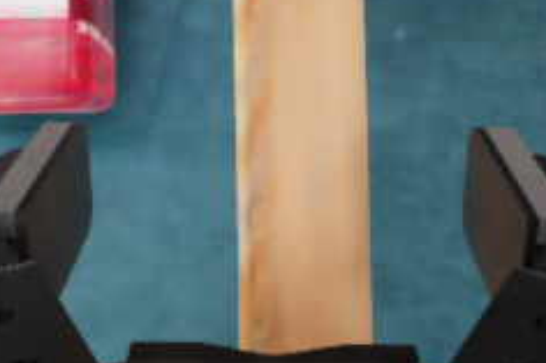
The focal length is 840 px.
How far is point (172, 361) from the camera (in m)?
0.088
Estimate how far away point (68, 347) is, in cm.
8.0
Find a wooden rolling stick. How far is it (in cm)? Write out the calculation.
Pixel: (292, 186)
Endpoints: (234, 50), (365, 47)
Span in the image = sqrt((365 - 234)^2 + (50 - 47)^2) = 131 px
Real span: about 2.5 cm
Depth = focal length * real span / span in the image = 840 * 2.5 / 131 = 16.0 cm
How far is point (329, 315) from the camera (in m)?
0.153
